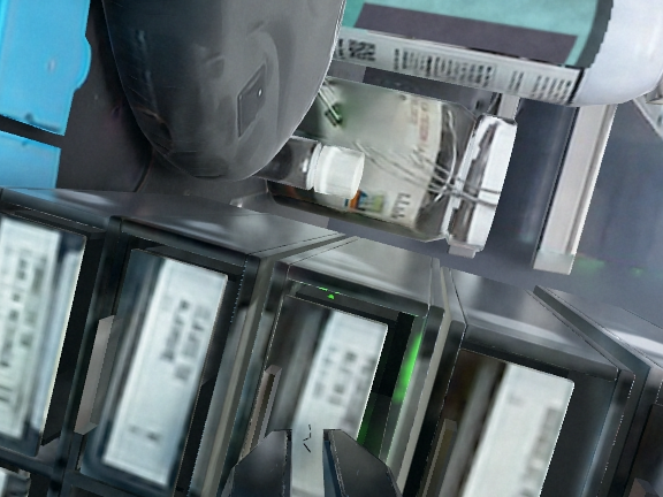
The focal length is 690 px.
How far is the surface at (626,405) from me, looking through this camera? Looks like 126 mm.
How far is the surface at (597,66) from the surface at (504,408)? Around 242 mm.
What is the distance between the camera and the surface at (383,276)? The surface at (383,276) sits about 147 mm away.
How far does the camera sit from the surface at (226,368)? Maybe 130 mm.
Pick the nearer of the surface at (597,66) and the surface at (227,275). The surface at (227,275), it seems.
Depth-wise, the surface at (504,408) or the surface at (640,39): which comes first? The surface at (504,408) is in front.
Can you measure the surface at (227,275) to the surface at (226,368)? That's roughly 19 mm.
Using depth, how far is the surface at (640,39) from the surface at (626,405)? Somewhere around 240 mm.
